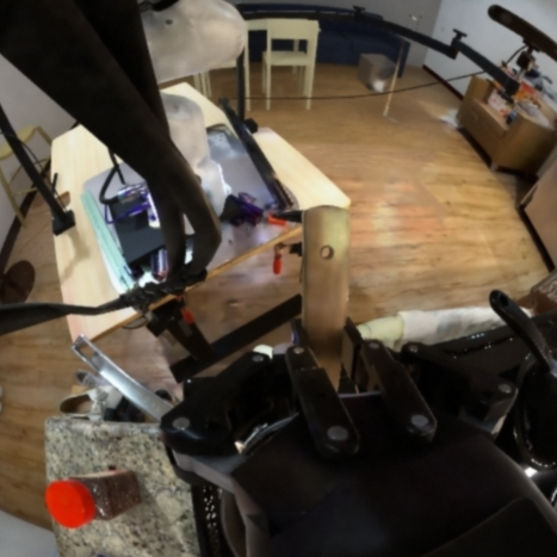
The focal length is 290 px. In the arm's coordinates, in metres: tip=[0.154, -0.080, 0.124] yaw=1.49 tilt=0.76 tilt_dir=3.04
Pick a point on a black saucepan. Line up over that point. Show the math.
Black saucepan: at (552, 393)
Going straight down, the gripper lands at: (292, 380)
Offset right in the picture ≈ 0.372 m
Offset up in the picture ≈ -0.088 m
Picture right, in the arm's axes = (cos(yaw), sin(yaw)) = (cos(1.49), sin(1.49)) = (0.081, 0.997)
Picture up, in the arm's axes = (-sin(yaw), cos(yaw)) = (-0.997, 0.081)
Move = offset right × picture right + offset up × picture up = 0.372 × (0.081, 0.997) + (-0.088) × (-0.997, 0.081) = (0.118, 0.364) m
Target = tip + move = (0.154, -0.080) + (0.118, 0.364) = (0.272, 0.284) m
Distance to move = √(0.118² + 0.364²) = 0.383 m
Lined up already (within 0.02 m)? 0.383 ≥ 0.02, so no
